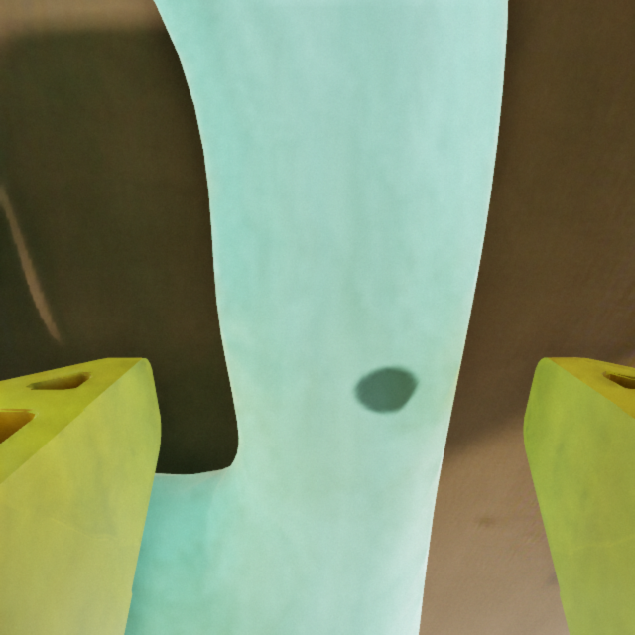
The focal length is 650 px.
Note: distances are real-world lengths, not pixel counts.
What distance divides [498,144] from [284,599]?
0.236ft

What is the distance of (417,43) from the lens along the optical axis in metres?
0.049

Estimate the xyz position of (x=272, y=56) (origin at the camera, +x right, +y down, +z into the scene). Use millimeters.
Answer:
(-3, -19, 49)

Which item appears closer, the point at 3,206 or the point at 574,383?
the point at 574,383

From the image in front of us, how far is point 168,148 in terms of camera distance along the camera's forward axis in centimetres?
9.4

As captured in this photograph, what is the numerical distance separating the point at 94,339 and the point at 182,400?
0.022 m

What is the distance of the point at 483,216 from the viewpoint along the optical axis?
64 millimetres

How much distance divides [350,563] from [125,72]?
7.0 centimetres

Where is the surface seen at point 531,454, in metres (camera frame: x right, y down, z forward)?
(0.029, 0.019, 0.088)

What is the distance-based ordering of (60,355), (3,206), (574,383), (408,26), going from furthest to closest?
(60,355), (3,206), (574,383), (408,26)

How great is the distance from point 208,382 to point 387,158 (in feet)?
0.271

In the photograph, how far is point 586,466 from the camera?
7.2cm

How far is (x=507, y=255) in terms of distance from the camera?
11.4 centimetres

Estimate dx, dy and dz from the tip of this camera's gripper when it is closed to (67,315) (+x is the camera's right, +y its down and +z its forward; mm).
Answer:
(-46, -11, 24)

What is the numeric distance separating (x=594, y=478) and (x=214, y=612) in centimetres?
5.5

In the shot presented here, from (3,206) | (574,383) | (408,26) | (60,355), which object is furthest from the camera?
(60,355)

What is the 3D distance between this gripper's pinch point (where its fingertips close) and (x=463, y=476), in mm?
82

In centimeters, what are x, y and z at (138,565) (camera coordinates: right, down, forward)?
(-2.7, 3.8, 10.0)

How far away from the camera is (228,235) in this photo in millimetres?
63

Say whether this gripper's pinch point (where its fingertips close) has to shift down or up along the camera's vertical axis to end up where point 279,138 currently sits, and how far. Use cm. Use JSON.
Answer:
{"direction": "up", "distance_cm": 2.5}

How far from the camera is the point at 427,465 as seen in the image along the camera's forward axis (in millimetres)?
80

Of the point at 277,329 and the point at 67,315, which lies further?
the point at 67,315

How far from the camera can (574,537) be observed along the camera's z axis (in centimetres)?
7.5

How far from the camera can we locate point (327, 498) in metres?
0.076

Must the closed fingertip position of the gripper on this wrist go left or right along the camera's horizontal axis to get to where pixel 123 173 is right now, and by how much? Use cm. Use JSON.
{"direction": "left", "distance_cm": 3.2}

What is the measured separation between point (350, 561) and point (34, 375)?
0.145 ft

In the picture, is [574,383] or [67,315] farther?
[67,315]
